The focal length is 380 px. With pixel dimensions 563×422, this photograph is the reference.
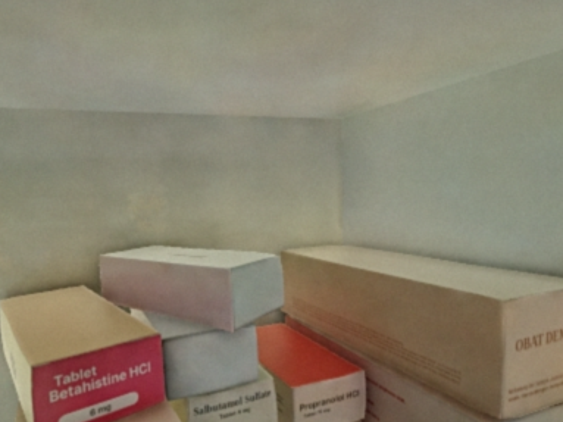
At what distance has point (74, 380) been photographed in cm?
14.7

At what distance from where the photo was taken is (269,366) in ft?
0.865

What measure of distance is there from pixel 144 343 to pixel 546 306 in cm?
19.7

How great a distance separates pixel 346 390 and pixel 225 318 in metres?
0.106

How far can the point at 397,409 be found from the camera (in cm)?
24.3

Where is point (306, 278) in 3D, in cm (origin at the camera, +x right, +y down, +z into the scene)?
(1.8, 6.2, 33.3)

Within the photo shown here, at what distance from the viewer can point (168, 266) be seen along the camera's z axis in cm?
22.4

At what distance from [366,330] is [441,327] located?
6.0cm

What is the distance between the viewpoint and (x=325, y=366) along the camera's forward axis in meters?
0.268

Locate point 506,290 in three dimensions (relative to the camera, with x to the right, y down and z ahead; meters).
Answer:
(0.109, 0.043, 0.215)

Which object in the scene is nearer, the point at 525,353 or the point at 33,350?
the point at 33,350

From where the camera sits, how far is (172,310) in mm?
224

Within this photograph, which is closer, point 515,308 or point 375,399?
point 515,308

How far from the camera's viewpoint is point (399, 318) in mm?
249

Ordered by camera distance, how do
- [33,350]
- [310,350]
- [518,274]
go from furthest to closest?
[310,350]
[518,274]
[33,350]

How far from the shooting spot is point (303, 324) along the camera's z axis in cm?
33.6

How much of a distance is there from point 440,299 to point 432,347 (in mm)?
29

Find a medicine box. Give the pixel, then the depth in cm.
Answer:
[108,377], 15.7 cm

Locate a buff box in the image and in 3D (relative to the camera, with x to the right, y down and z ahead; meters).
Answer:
[472,318], at (0.092, 0.057, 0.210)
